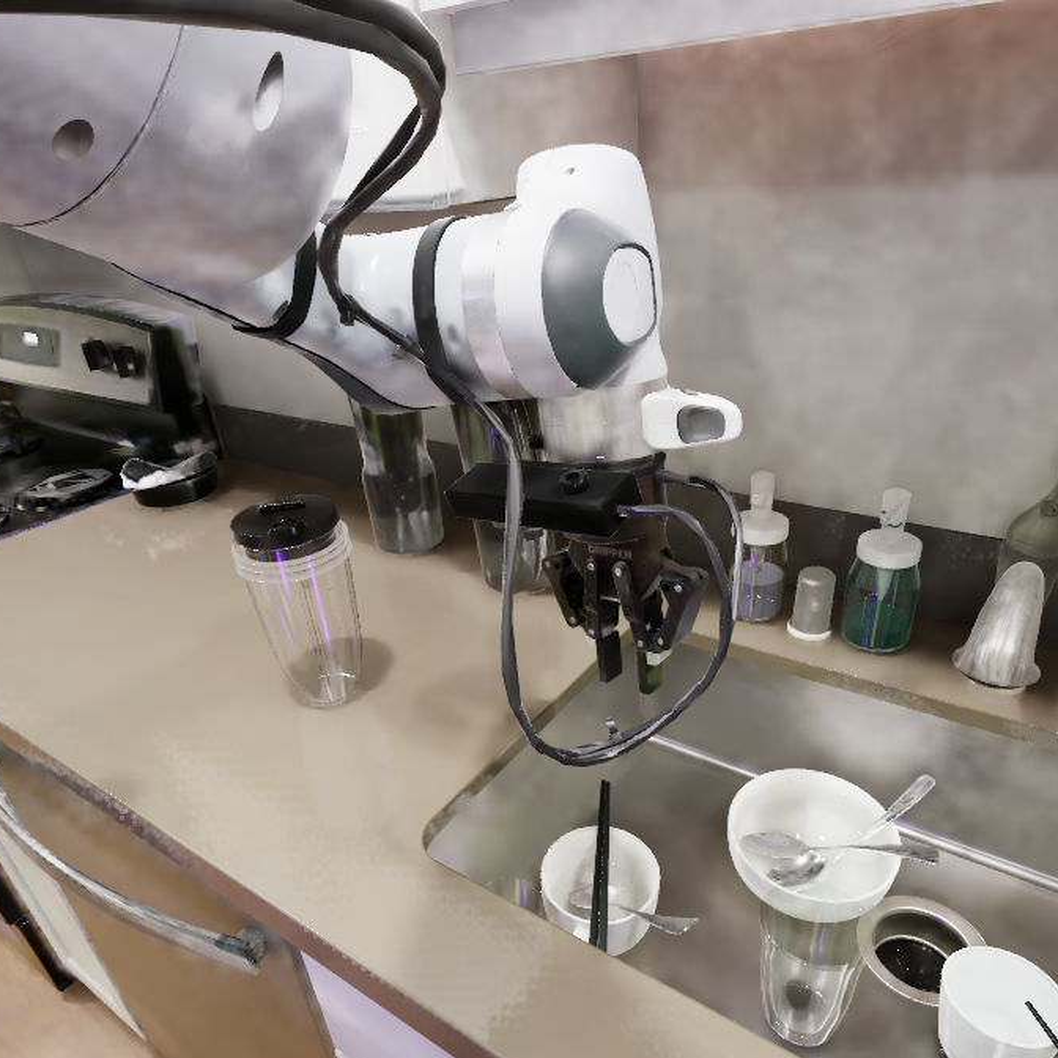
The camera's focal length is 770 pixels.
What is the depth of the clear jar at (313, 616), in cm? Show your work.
Physical size ≈ 8.7 cm
Edge pixels: (263, 626), (357, 608)
Size in the image = √((357 − 263)² + (626 − 608)²) = 96 px
Distance from the camera = focal length × physical size / size in the image = 770 × 8.7 / 96 = 69.8 cm
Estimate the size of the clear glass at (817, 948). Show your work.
Physical size ≈ 12.9 cm
Edge pixels: (817, 881), (817, 1045)
Size in the image = 1045 − 881 = 164 px
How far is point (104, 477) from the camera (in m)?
1.375
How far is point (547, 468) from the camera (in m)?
0.474
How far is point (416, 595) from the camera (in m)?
0.962
